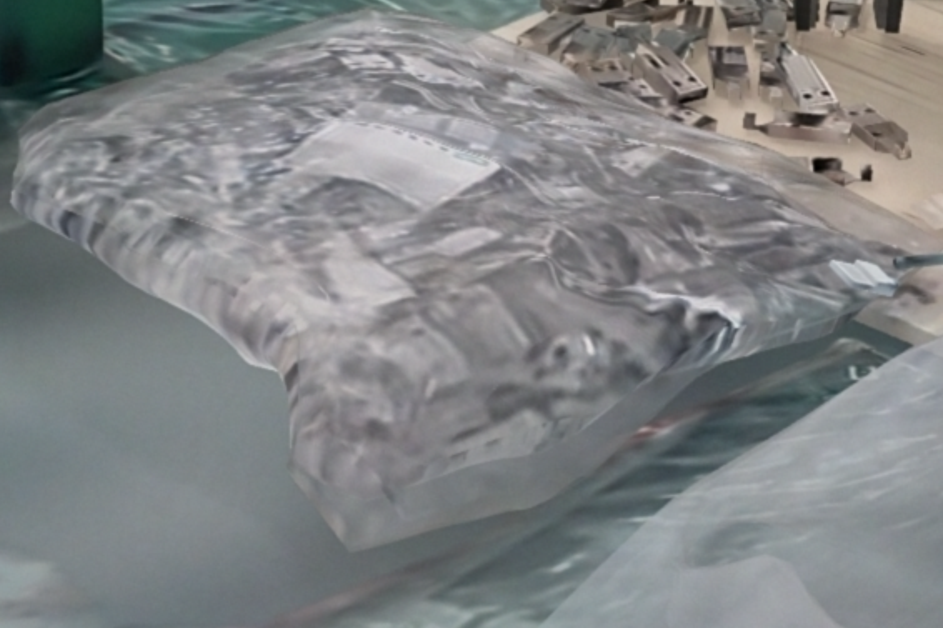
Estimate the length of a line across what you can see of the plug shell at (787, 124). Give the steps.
Physical span ~ 3.6 cm
Endpoints: (743, 120), (851, 131)
Apparent span = sqrt((851 - 743)**2 + (131 - 120)**2) = 109 px
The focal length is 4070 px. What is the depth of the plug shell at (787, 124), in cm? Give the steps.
Distance from the camera = focal length * physical span / apparent span = 4070 * 3.6 / 109 = 134.4 cm
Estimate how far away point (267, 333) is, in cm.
110.3
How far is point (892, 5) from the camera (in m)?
1.38
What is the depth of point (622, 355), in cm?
112.4
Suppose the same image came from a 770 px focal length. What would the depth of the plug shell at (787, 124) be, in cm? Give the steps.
Distance from the camera = focal length * physical span / apparent span = 770 * 3.6 / 109 = 25.4 cm
